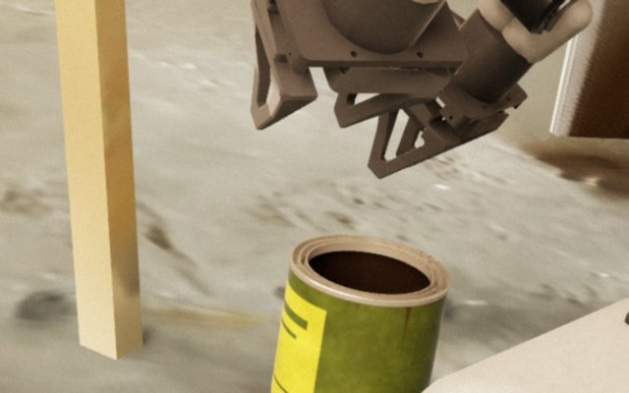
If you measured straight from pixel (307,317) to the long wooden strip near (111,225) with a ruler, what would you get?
Around 16.1 centimeters.
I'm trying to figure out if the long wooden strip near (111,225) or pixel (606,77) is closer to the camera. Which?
The long wooden strip near (111,225).
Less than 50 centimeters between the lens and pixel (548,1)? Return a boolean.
False
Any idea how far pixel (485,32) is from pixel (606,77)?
Around 60.7 centimeters.
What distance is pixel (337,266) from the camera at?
Around 86.4 centimeters.
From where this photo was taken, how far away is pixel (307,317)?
Around 78.8 centimeters.
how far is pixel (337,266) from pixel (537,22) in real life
Around 20.5 centimeters.
